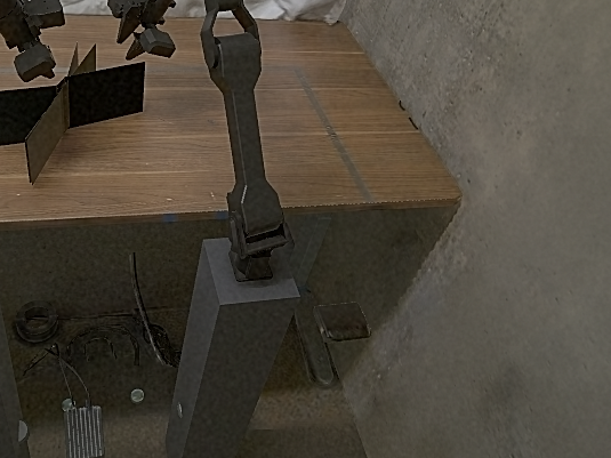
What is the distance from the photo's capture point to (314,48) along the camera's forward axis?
1.58m

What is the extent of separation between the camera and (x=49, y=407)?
5.282 ft

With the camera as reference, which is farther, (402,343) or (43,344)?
(43,344)

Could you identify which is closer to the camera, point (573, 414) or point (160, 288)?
point (573, 414)

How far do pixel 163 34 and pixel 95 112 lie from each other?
247mm

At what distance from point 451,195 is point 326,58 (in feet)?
1.75

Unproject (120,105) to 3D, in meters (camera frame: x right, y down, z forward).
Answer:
(-0.394, -0.262, 1.175)

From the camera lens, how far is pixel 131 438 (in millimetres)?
1625

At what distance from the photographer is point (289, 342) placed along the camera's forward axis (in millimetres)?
1976

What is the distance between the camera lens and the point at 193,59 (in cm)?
141.2

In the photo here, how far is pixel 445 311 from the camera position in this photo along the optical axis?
138.3 cm

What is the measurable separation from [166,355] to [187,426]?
52.8 centimetres

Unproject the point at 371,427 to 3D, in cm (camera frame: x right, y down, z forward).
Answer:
(17.2, 55.3, 174.2)

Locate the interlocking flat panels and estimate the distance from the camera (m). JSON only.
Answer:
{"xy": [117, 93], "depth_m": 1.147}

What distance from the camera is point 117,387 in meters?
1.71

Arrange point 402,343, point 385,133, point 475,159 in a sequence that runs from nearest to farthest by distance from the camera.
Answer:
point 475,159, point 385,133, point 402,343

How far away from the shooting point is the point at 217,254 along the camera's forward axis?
1.02 meters

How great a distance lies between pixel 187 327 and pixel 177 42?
28.83 inches
